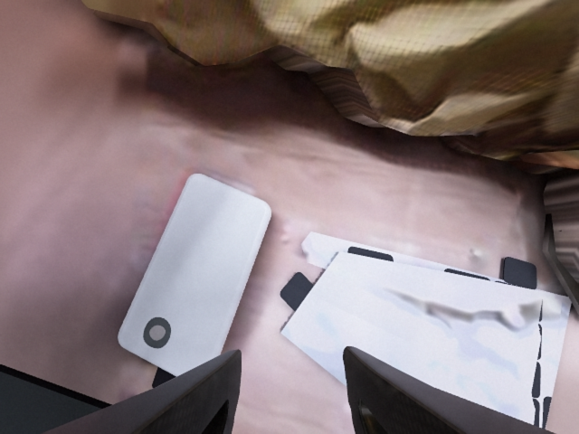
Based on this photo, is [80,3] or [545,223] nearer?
[545,223]

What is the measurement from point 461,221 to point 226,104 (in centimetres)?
25.5

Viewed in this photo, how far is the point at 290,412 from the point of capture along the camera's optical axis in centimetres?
14.0

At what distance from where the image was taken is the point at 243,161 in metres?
0.173

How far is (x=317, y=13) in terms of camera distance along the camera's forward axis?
125 millimetres

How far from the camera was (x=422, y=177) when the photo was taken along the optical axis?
0.167 m

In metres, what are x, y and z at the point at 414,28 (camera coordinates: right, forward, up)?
(0.080, 0.112, 0.120)

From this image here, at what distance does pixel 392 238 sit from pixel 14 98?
0.416 meters

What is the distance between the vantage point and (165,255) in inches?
5.69

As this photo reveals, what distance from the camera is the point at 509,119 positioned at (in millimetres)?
124

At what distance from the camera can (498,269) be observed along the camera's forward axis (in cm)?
15.4

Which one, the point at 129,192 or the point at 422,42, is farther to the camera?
the point at 129,192

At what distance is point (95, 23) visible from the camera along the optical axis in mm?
202

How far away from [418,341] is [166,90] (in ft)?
1.094

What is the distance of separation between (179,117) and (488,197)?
0.311 metres

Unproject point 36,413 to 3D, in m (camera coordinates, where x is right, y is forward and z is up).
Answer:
(-1.046, 0.728, -0.814)
